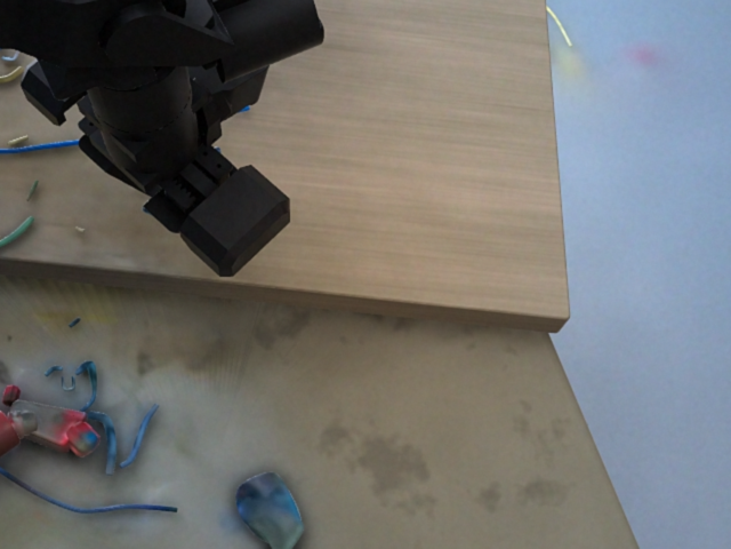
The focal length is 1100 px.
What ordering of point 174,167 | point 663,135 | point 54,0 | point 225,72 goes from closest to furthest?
1. point 54,0
2. point 225,72
3. point 174,167
4. point 663,135

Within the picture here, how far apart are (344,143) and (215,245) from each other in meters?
0.21

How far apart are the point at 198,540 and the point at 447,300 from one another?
0.791 ft

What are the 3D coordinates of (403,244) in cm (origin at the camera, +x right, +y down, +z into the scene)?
(2.8, -2.2, 80.8)

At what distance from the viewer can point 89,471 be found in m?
0.72

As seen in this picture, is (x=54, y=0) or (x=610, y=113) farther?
(x=610, y=113)

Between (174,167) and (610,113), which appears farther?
(610,113)

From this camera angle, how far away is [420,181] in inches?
32.89

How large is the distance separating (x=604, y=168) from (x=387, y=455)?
2.637 feet

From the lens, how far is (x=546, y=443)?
2.580 feet

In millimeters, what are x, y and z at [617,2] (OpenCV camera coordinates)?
(366, -394, 1595)

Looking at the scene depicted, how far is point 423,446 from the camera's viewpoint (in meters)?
0.77

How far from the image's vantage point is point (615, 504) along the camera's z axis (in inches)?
30.48

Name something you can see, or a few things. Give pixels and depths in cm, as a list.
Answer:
- yellow wire offcut [15,72]: 81.3 cm
- long blue wire [58,145]: 79.4 cm
- bent blue strip [109,427]: 73.3 cm

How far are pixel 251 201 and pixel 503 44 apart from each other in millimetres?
339

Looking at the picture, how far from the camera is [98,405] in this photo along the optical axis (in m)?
0.74

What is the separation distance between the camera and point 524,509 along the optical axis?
76.2cm

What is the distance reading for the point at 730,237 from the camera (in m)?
1.44
